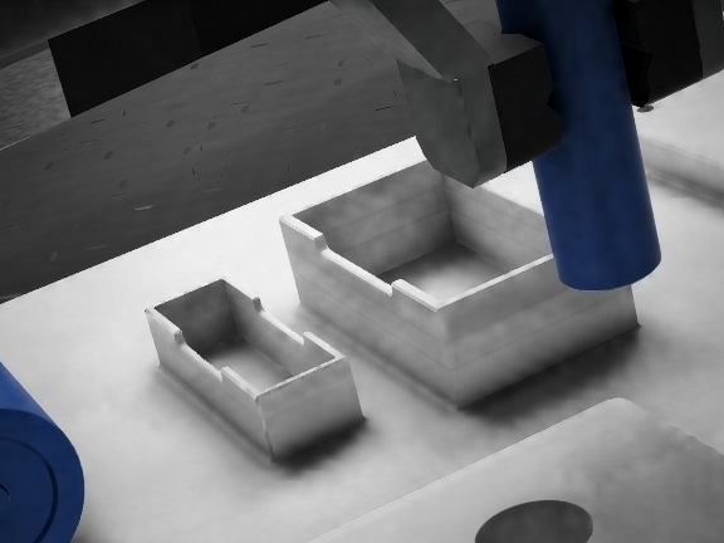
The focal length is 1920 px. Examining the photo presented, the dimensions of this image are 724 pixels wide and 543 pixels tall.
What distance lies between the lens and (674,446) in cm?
28.5

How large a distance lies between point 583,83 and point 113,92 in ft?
1.80

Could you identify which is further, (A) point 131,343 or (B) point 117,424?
(A) point 131,343

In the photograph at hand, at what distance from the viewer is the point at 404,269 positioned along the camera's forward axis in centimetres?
39.8

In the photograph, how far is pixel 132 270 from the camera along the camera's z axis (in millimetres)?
432

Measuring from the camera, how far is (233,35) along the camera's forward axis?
72.8 cm

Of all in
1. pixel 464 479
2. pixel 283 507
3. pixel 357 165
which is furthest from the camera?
pixel 357 165

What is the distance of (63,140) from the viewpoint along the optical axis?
1.799 ft

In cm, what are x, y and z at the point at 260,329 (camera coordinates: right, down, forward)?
(-2.0, 1.1, 37.2)

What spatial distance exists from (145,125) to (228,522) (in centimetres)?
24.0

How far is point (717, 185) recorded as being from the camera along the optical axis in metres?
0.39

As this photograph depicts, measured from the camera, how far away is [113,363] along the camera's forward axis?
389mm

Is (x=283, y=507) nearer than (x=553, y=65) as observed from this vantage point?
No

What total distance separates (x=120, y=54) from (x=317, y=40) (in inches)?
8.73

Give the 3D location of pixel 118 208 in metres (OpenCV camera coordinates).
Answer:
(-0.062, -0.016, 0.487)

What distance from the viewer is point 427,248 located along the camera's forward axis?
40.2 centimetres

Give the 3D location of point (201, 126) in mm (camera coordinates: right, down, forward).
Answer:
(-44, -40, 531)

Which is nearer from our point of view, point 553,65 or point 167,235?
point 553,65

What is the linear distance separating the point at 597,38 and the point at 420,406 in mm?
94

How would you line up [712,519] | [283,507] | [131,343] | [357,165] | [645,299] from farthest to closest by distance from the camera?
[357,165]
[131,343]
[645,299]
[283,507]
[712,519]

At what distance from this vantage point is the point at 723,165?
1.279 feet

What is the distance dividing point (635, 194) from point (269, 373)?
0.11 metres

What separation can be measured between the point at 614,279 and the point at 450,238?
0.12 metres
